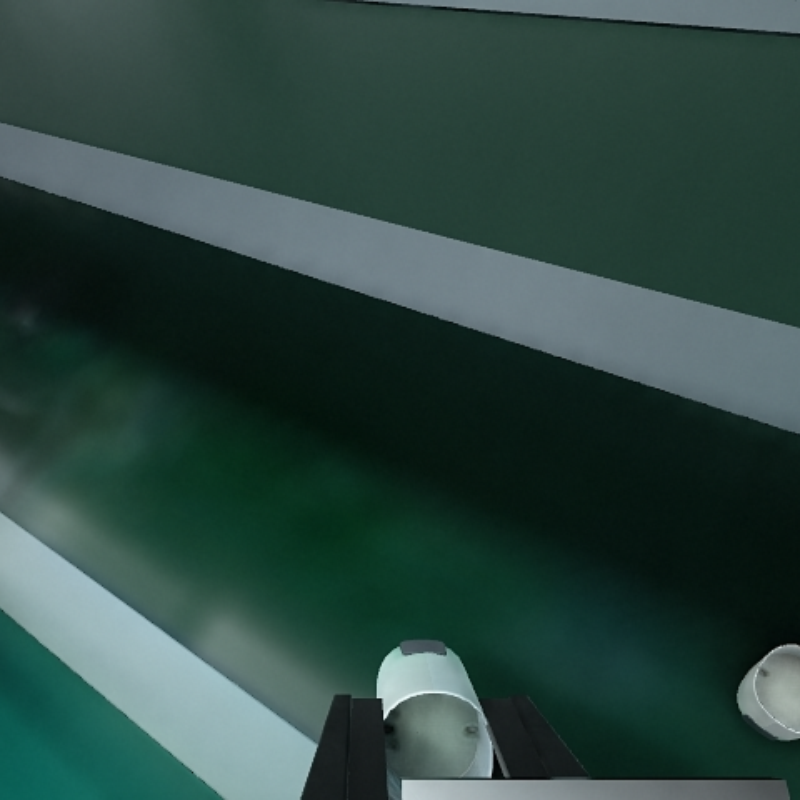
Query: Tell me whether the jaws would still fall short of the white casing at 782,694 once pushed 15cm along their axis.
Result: nope
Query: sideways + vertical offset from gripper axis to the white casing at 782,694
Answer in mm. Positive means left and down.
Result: (-140, 23)
